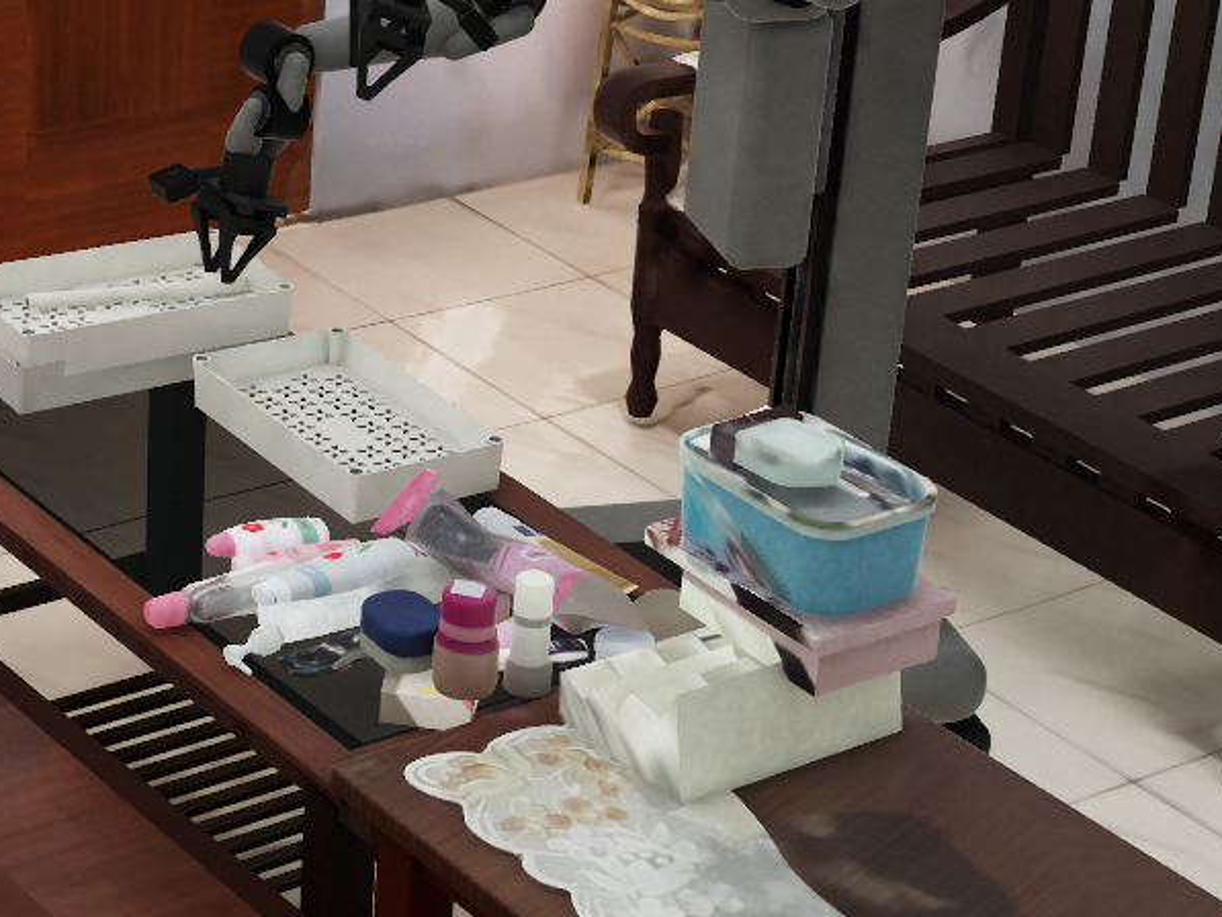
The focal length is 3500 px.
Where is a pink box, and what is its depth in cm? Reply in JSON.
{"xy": [764, 629], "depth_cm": 307.8}
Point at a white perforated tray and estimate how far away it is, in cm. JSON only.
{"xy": [308, 355], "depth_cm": 379.5}
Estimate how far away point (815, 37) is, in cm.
362.0
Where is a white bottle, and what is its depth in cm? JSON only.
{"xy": [359, 559], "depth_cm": 329.1}
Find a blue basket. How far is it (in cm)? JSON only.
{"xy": [799, 504], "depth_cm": 306.1}
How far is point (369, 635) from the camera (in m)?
3.188
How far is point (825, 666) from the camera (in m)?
3.035
